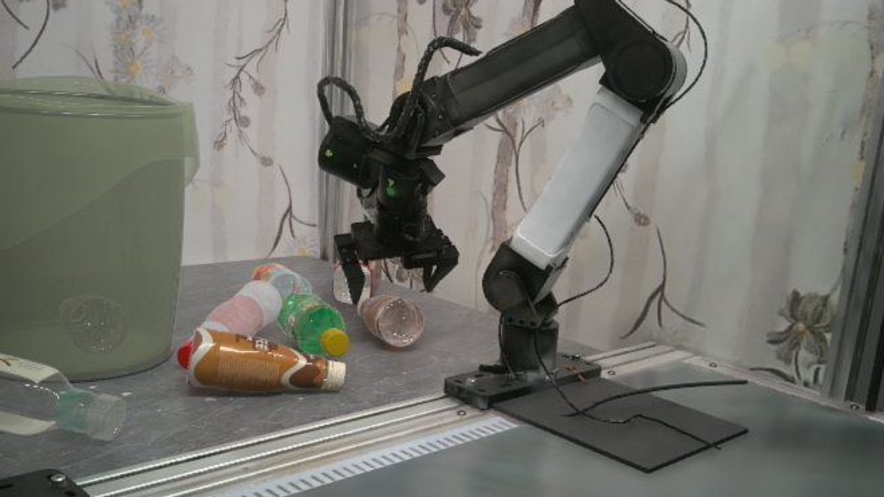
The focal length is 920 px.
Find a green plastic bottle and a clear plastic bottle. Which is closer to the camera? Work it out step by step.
Green plastic bottle: pixel (298, 308), depth ≈ 111.4 cm
Clear plastic bottle: pixel (48, 395), depth ≈ 80.6 cm
Depths: 80.6 < 111.4
Closer to the camera: clear plastic bottle
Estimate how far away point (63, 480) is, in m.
0.681
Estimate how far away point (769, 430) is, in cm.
97.0
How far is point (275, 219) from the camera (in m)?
1.707
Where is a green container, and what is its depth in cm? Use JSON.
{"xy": [56, 146], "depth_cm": 85.7}
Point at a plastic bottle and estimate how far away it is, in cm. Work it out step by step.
Pixel: (389, 323)
Endpoints: (385, 342), (397, 296)
Size in pixels = √((397 - 385)² + (342 - 296)²) = 48 px
Physical size ≈ 5.9 cm
Depth = focal length × physical size / size in pixels = 920 × 5.9 / 48 = 113.1 cm
